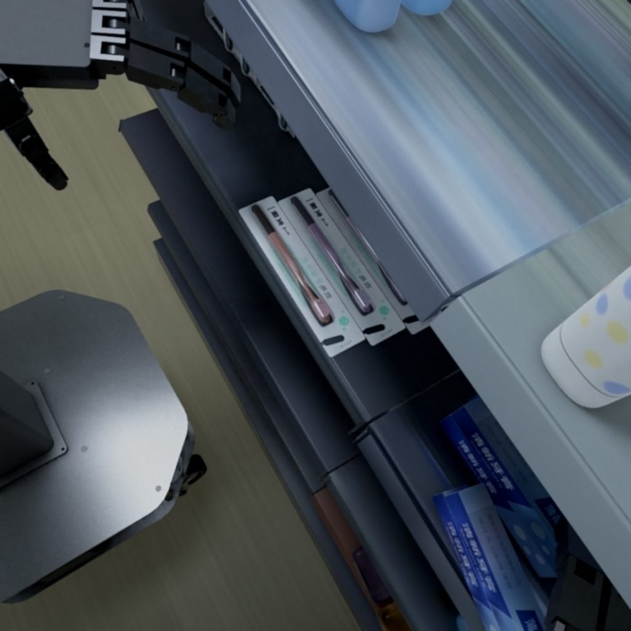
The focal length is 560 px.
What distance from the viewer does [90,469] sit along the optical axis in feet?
3.756

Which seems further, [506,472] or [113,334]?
[113,334]

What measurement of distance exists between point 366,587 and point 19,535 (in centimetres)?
70.1

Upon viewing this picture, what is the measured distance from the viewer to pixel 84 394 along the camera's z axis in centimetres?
120.6

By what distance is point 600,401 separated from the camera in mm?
293

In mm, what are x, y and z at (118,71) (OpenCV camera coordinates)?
(-185, -230, 530)

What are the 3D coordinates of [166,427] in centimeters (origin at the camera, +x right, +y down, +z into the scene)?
(-31.5, 23.8, 119.4)

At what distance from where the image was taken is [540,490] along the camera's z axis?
1.844 ft

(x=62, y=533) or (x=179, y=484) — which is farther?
(x=179, y=484)

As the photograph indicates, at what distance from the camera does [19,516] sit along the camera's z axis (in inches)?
43.22

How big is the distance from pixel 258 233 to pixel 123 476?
0.673m

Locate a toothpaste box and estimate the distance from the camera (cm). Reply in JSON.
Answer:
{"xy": [476, 513], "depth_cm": 54.8}

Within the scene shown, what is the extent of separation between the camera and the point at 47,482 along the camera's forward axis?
112.8cm

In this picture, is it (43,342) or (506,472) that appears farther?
(43,342)

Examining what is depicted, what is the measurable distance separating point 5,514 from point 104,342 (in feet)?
1.272

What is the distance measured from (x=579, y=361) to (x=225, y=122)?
0.464 meters

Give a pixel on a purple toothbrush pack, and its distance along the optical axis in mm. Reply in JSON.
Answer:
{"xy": [358, 294], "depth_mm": 700}

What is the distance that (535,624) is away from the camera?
20.15 inches

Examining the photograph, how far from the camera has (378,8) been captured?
39.5cm
